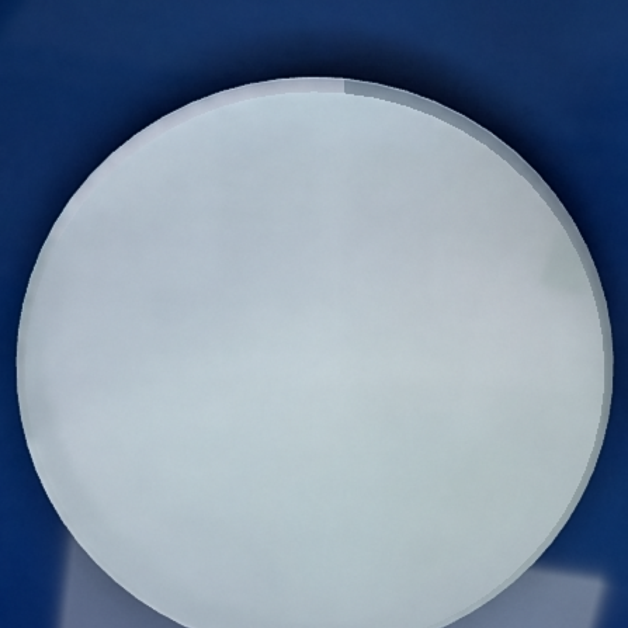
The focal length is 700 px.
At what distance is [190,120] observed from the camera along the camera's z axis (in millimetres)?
87

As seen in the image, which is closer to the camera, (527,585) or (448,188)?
(448,188)

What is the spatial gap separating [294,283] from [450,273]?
20mm

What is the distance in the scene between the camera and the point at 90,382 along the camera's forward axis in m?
0.09

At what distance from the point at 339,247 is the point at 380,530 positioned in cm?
4.0

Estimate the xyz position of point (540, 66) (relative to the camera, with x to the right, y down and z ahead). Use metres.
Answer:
(0.032, -0.035, 0.098)

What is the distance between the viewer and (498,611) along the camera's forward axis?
11.5 centimetres

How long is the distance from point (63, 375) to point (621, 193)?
0.08 meters

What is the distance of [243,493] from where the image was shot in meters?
0.10

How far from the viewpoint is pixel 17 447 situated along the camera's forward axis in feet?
0.36

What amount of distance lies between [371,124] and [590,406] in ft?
0.16

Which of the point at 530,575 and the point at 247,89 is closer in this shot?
the point at 247,89

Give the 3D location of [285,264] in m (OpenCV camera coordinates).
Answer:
(-0.004, -0.006, 0.091)

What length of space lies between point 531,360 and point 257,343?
36 mm

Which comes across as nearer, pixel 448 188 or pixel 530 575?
pixel 448 188

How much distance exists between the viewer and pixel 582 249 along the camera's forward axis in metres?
0.09

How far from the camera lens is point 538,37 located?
97mm

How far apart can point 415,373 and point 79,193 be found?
5.0 cm

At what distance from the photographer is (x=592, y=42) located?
0.10 m

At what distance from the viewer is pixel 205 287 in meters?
0.09

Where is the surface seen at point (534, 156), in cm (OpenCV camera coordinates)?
(3.2, -2.3, 10.0)
